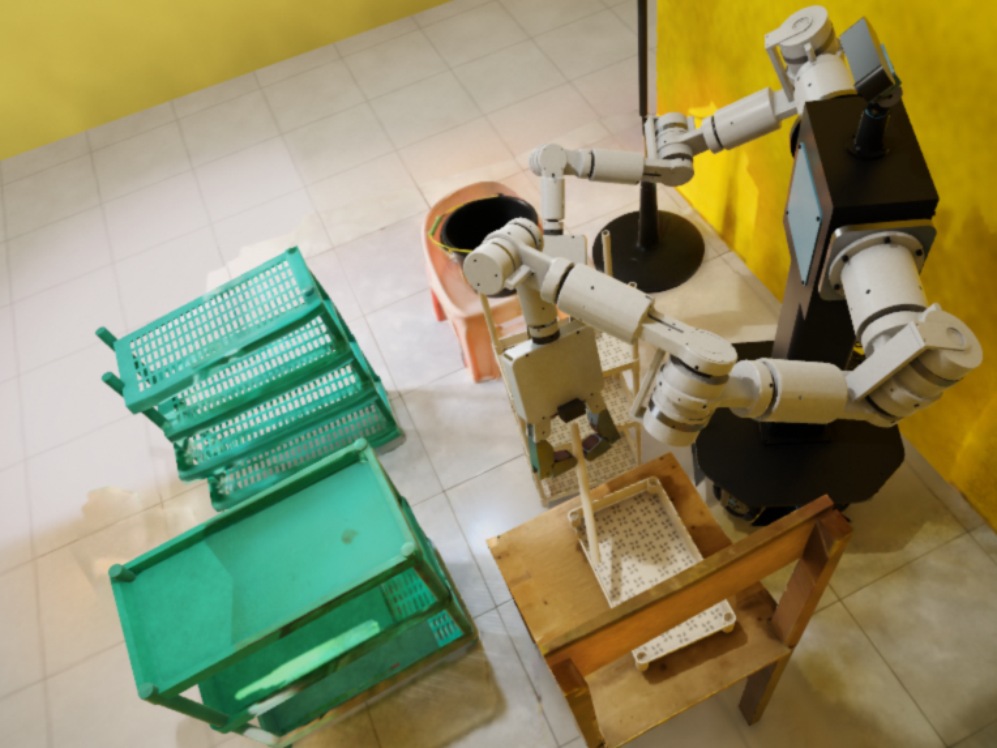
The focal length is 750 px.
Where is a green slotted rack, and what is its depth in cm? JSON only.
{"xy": [145, 400], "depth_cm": 181.3}
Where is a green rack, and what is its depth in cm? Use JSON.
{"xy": [321, 595], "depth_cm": 151.1}
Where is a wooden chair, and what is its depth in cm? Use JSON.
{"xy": [653, 696], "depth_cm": 130.3}
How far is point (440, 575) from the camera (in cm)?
175.8
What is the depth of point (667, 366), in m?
1.040
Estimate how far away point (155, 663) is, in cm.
147.6
